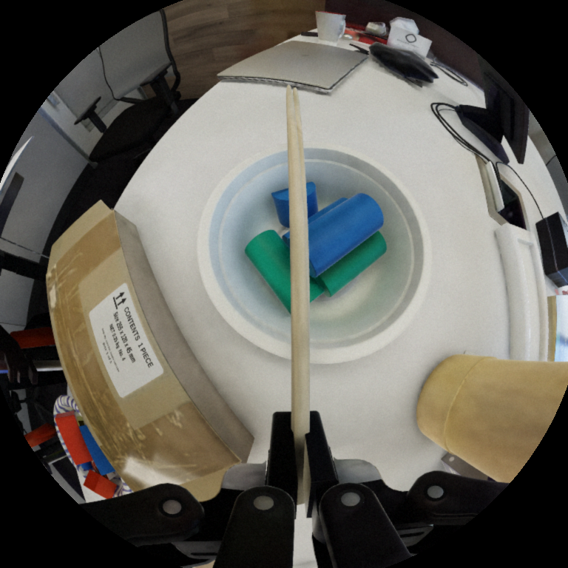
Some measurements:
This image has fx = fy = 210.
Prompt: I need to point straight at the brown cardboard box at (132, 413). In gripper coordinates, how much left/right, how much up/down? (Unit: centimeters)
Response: Left 11.6 centimeters, down 3.6 centimeters.

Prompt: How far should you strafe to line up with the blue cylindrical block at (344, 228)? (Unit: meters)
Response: Right 0.030 meters.

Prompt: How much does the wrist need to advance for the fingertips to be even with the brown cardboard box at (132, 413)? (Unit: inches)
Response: Around 1.4 inches.

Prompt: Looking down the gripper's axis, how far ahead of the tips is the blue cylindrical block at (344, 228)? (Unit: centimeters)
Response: Around 4.5 centimeters.

